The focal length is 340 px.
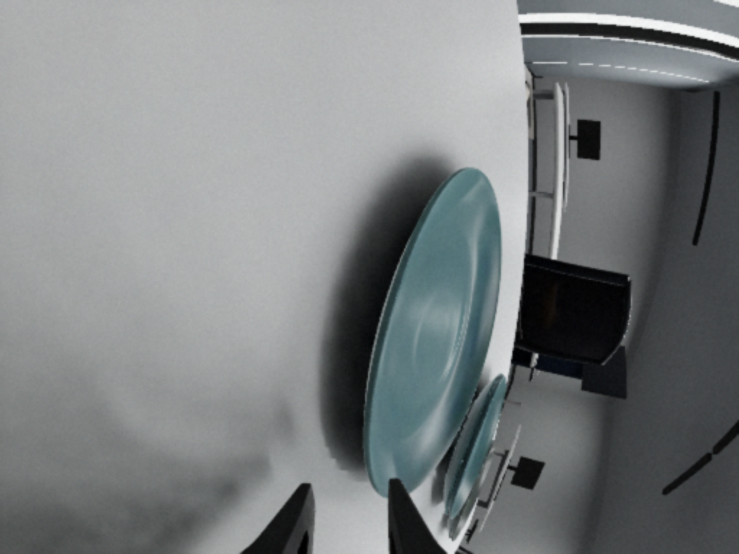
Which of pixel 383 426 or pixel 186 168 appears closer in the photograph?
pixel 186 168

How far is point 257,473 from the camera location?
0.092m

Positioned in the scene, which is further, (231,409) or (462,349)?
(462,349)

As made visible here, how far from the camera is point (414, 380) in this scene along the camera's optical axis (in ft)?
0.576

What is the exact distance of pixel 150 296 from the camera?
0.197 feet

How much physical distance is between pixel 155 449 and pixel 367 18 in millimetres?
149

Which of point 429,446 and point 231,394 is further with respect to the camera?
point 429,446

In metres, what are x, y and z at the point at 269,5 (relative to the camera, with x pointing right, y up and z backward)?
(-0.026, 0.072, -0.066)

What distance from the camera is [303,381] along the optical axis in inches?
4.18

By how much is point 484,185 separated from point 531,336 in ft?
3.946

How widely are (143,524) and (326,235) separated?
3.98 inches

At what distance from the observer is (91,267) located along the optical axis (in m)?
0.048

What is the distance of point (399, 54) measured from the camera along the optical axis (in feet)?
0.394

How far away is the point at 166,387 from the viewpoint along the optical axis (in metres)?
0.065

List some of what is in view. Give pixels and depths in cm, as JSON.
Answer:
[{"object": "teal plate", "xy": [453, 270], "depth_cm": 19.7}]

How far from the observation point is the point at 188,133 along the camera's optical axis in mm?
60

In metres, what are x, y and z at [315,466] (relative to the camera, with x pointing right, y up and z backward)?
(-0.021, -0.075, -0.119)

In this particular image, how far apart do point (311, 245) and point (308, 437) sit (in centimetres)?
6.9
